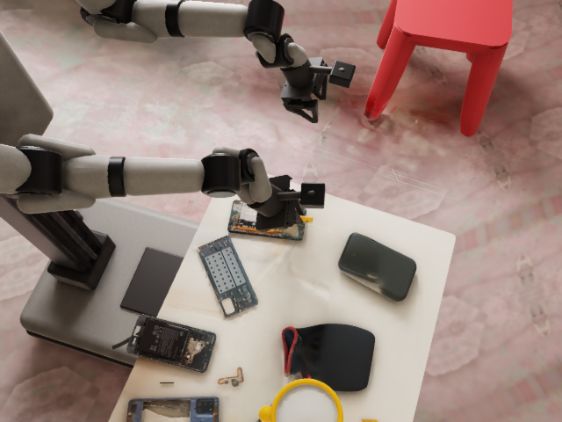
- Quick question, how long is the black open phone at (198, 354)?
(A) 28.1 centimeters
(B) 15.5 centimeters
- (B)
- I need the width of the open phone at (176, 341).
(A) 6.1 centimeters
(B) 2.7 centimeters
(C) 1.8 centimeters
(D) 4.1 centimeters
- (A)
- Need the bigger of the dark grey phone back cover at (232, 287) and the open phone at (176, 341).
(A) the dark grey phone back cover
(B) the open phone
- (A)
- I need the actual distance from the black open phone at (198, 354) to the black case at (362, 255), not the on-screen one.
(A) 80.2 centimeters
(B) 36.5 centimeters
- (B)
